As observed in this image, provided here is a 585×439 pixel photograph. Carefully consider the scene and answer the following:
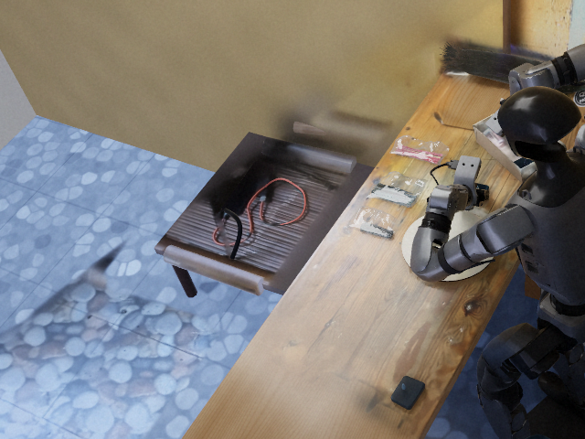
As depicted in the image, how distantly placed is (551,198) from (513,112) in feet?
0.60

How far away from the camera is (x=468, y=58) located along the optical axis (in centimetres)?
212.4

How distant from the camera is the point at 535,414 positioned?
7.768ft

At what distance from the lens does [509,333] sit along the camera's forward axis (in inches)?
71.30

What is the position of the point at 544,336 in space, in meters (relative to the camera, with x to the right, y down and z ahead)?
(0.553, 0.256, 1.760)

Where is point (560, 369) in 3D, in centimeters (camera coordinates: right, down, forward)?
(74.3, 41.4, 222.2)

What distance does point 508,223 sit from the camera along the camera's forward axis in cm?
150.8

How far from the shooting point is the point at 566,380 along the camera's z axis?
2.27 m

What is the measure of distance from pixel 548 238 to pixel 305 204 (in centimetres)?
128.2

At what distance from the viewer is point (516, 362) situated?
1786 millimetres

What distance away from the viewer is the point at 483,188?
1.90 metres

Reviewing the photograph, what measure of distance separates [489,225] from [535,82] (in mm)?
353

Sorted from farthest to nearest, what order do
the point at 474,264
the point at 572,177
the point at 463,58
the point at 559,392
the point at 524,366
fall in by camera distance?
the point at 559,392 > the point at 463,58 > the point at 524,366 > the point at 474,264 > the point at 572,177

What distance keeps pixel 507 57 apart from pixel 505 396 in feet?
2.87

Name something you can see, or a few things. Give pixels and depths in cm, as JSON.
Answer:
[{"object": "black rounded rectangular block", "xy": [407, 395], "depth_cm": 157.6}]

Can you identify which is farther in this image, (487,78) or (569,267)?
(487,78)

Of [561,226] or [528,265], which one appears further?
[528,265]

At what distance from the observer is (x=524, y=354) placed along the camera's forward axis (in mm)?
1764
